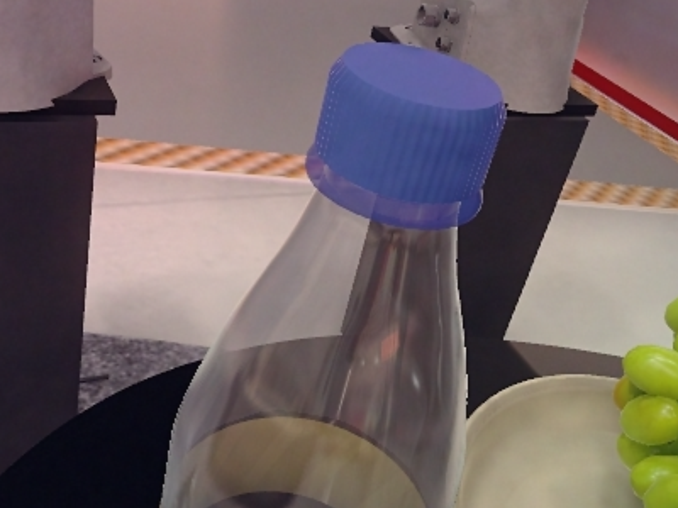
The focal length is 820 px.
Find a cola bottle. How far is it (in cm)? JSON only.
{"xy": [297, 356], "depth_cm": 14.2}
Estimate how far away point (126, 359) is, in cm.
93.1
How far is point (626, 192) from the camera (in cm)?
167.1
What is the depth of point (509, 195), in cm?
86.1
